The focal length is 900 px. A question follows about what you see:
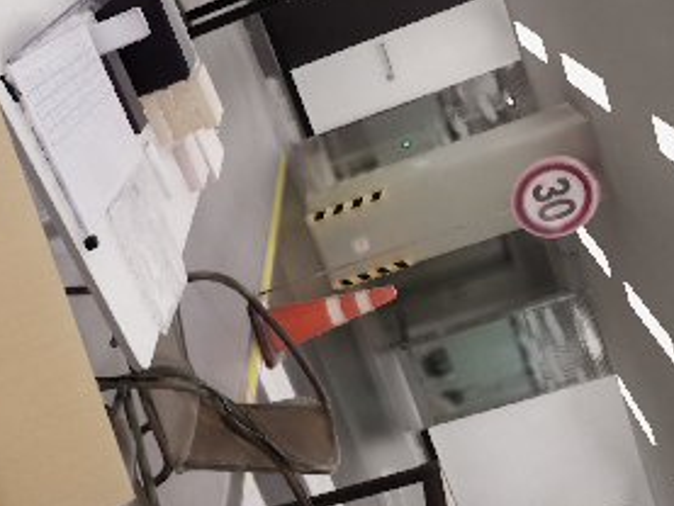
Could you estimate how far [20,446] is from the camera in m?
0.402

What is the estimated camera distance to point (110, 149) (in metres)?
1.330

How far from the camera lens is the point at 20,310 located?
417 mm

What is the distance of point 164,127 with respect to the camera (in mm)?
1647

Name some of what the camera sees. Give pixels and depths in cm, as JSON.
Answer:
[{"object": "laptop", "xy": [52, 81], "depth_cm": 118.0}]

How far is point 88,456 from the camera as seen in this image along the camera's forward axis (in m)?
0.427

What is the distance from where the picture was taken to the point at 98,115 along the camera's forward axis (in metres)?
1.324

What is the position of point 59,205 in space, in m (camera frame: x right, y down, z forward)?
(-0.355, -0.060, 1.105)

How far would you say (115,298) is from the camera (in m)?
1.191

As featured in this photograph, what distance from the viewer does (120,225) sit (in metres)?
1.278
